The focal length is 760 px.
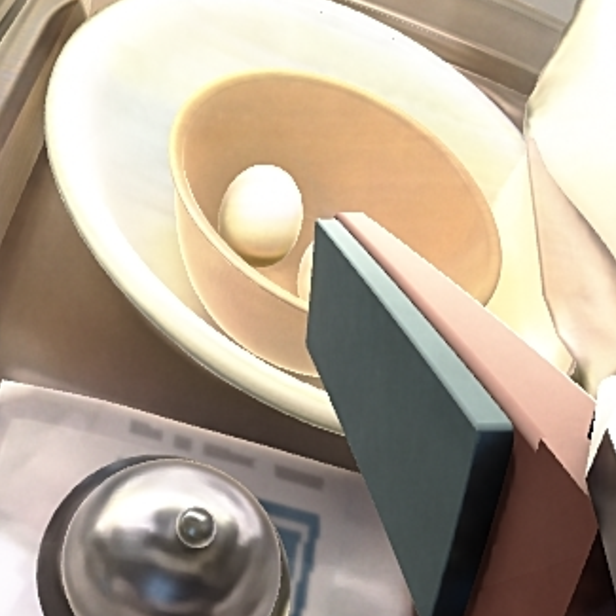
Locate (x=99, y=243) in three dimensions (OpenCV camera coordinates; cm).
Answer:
(-6.8, -2.2, 24.0)

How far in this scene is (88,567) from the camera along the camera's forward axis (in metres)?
0.20

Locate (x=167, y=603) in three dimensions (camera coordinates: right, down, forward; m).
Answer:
(-0.037, 0.083, 0.198)

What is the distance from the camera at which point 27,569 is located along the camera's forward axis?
0.706 ft

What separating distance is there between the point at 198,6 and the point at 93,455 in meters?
0.23

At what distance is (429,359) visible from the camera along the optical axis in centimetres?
6.3

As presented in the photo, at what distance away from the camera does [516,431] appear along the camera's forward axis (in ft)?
0.17

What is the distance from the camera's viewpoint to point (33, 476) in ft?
0.77

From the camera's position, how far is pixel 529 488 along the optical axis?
0.05 m

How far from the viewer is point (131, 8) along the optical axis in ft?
1.06

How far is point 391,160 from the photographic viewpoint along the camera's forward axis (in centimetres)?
36.1
